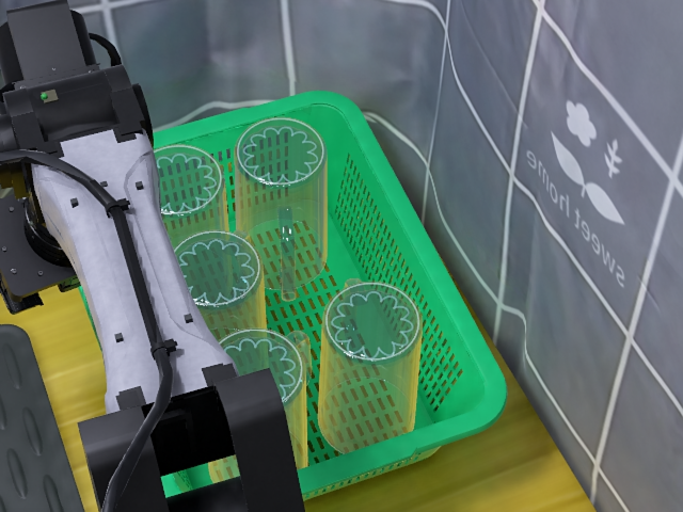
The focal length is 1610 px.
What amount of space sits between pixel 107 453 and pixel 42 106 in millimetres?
230

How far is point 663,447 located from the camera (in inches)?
41.80

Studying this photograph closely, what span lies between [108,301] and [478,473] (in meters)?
0.537

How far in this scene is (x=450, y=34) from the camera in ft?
3.952

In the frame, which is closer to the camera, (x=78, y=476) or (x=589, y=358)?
(x=589, y=358)

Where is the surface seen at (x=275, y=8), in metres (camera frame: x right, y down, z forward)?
(-0.053, -0.199, 1.291)

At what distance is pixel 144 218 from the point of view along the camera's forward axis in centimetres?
80.5

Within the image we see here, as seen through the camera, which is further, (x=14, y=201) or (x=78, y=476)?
(x=78, y=476)

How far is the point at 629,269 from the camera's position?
1019 mm

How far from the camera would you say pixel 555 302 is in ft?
3.765

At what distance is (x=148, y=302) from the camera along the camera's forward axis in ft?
2.492

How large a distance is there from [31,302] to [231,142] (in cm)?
33.0

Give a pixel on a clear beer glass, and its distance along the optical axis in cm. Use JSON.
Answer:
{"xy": [296, 189], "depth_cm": 123.1}

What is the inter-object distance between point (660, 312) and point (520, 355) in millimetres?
308

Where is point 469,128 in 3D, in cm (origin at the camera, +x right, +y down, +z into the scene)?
(9.4, -9.4, 119.3)

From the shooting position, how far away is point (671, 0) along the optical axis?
861 mm

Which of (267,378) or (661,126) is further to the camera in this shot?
(661,126)

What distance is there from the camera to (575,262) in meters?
1.092
